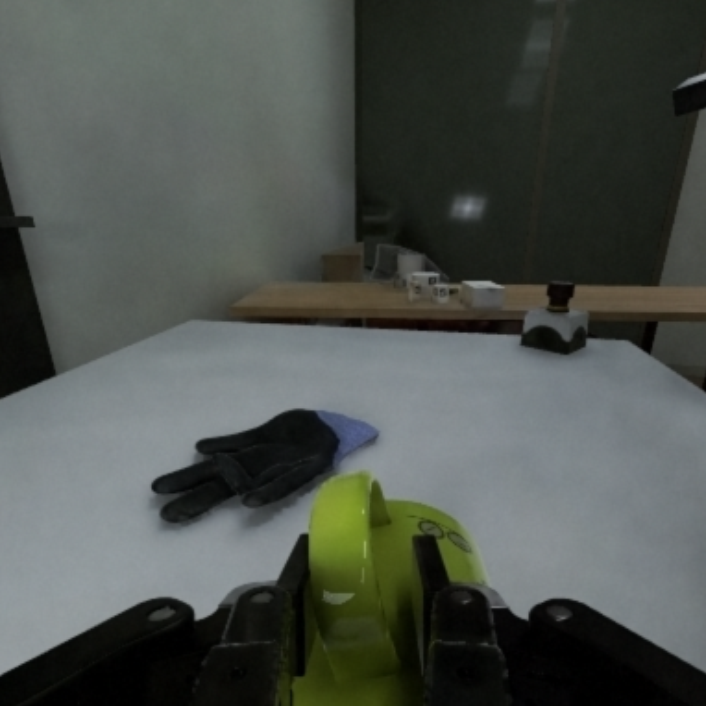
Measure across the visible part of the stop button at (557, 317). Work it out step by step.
Actual span: about 10.6 cm
Edge pixels: (551, 352), (564, 283)
Span in the image = sqrt((564 - 551)^2 + (352 - 283)^2) = 70 px
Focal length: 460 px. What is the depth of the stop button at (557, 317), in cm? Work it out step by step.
Depth = focal length * actual span / span in the image = 460 * 10.6 / 70 = 69.7 cm
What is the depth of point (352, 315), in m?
1.274
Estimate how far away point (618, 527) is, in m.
0.311
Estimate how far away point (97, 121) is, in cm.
96.2
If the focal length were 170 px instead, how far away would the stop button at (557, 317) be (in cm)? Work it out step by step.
Depth = focal length * actual span / span in the image = 170 * 10.6 / 70 = 25.7 cm
